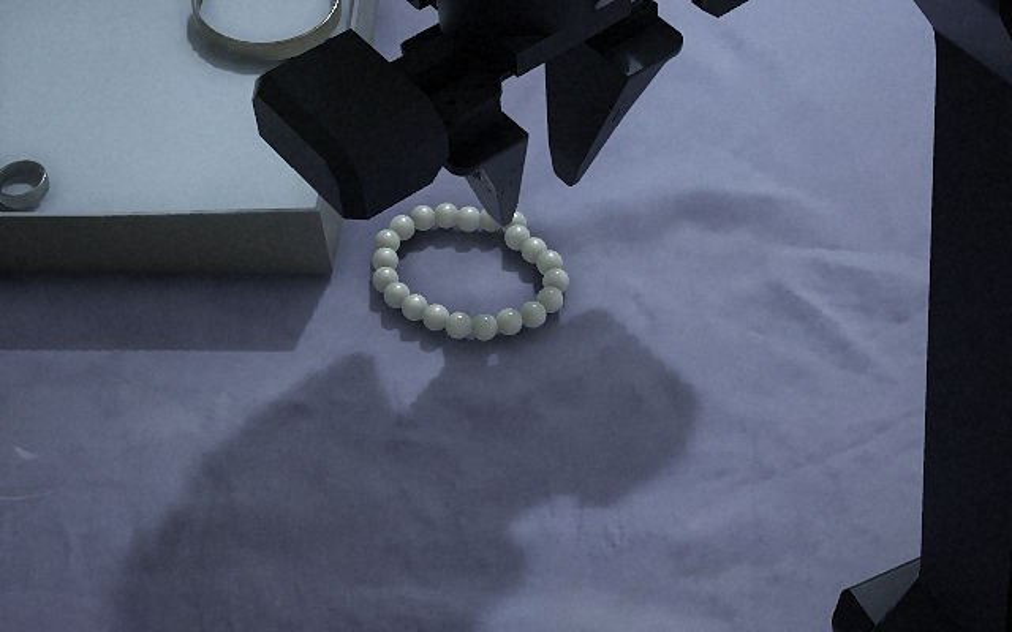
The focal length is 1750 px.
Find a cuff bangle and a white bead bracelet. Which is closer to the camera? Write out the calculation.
Cuff bangle: pixel (329, 26), depth ~ 77.4 cm
White bead bracelet: pixel (546, 259), depth ~ 67.8 cm
Compare the depths: 67.8 < 77.4
Closer: white bead bracelet
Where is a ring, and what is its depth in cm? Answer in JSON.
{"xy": [21, 203], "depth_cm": 71.6}
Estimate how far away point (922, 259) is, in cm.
68.3
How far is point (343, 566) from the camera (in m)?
0.605
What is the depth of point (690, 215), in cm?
70.3
